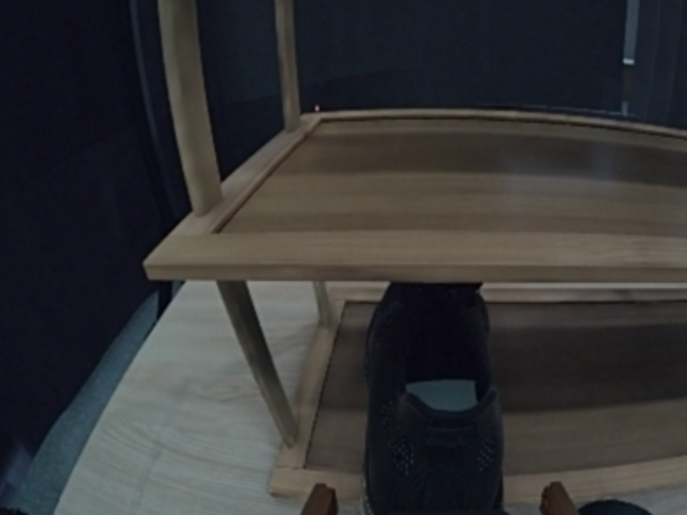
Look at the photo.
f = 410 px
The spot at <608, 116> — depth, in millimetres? roughly 1413 mm
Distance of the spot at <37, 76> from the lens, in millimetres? roughly 1141 mm
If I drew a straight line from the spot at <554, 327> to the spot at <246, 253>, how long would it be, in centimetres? roughly 29.7 cm
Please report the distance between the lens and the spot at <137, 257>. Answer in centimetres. roughly 181.8 cm
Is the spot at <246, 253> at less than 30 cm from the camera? yes
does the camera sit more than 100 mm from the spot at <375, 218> yes
